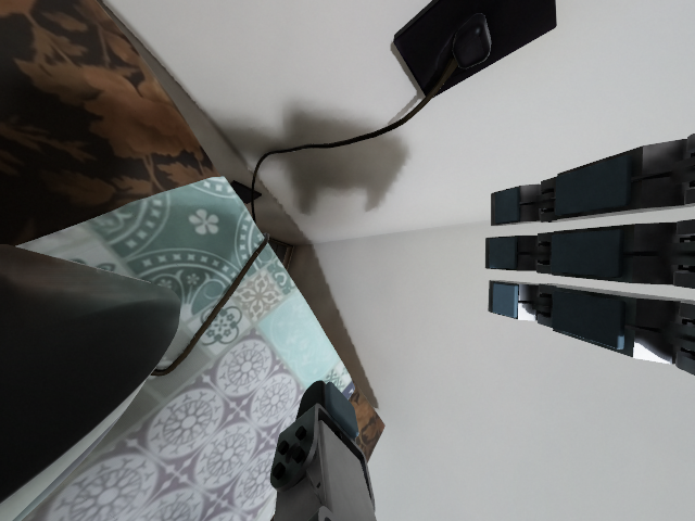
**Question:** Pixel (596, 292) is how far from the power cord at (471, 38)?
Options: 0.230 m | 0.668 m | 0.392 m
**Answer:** 0.230 m

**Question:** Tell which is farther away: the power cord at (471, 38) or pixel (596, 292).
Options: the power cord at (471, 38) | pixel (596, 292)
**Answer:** the power cord at (471, 38)

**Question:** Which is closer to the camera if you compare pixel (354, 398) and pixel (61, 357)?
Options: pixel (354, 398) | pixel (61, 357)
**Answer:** pixel (61, 357)

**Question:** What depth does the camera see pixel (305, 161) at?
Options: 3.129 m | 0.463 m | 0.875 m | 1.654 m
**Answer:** 0.463 m

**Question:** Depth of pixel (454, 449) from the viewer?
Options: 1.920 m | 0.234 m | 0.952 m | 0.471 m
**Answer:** 0.471 m

